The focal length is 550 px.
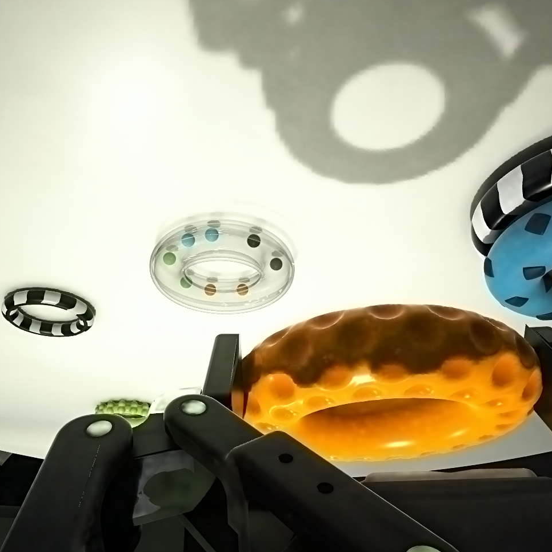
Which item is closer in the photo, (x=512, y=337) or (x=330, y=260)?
(x=512, y=337)

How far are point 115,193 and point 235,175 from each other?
0.208 ft

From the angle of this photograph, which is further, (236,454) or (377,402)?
(377,402)

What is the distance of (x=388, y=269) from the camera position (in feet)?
1.14

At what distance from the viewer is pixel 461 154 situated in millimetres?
259

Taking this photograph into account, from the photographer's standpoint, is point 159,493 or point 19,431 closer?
point 159,493

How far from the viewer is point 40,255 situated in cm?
33.0

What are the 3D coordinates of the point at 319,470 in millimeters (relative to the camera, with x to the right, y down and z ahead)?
(7, 31, 88)

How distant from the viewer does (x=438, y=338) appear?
0.414ft

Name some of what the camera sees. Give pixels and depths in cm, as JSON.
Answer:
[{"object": "transparent ring", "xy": [168, 262], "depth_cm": 29.7}, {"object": "yellow orange ring", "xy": [343, 393], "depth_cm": 13.0}]

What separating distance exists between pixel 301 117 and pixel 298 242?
0.10 m

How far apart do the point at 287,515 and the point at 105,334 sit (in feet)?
1.21

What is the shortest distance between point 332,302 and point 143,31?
0.755ft

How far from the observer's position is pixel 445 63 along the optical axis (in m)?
0.21

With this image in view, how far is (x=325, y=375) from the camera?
13.0 centimetres

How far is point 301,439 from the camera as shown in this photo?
17.0cm

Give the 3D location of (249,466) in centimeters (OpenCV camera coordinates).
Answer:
(-0.4, 3.1, 9.0)

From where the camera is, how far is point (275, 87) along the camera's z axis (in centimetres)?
22.4
